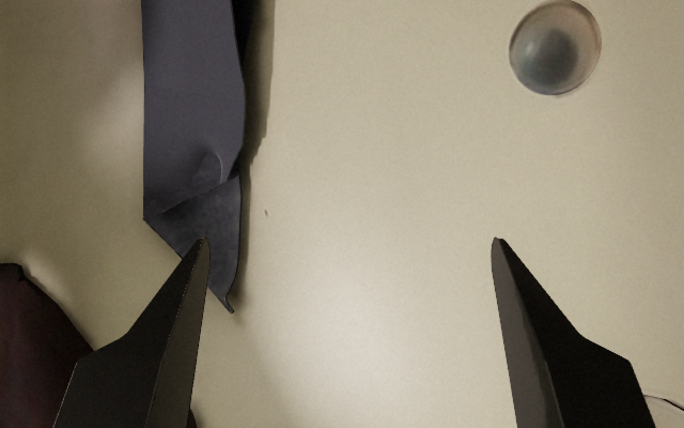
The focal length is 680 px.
the spot at column 300, row 172 L/R of the fingertips = left
the spot at column 98, row 179 along-axis offset from the fingertips (metres) = 0.170
the spot at column 98, row 179 left/right of gripper = left
the spot at column 461, row 377 left-right relation to gripper = right
fingers to the spot at column 461, row 377 forward along the tool axis (metres) = 0.044
fingertip plane to the spot at column 300, row 172 (metres) = 0.112
